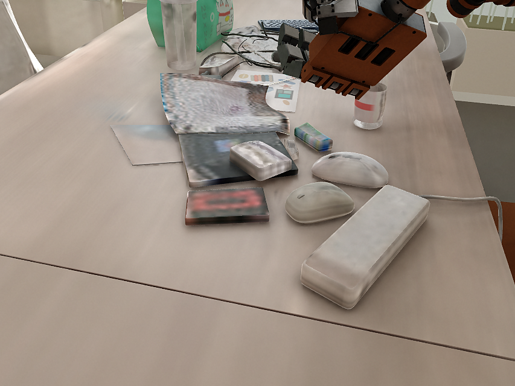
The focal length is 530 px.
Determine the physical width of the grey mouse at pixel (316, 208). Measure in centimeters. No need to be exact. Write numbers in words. Six centimetres
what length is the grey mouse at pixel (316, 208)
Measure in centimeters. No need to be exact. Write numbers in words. Ten centimetres
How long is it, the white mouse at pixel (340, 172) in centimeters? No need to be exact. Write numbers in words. Thirteen centimetres
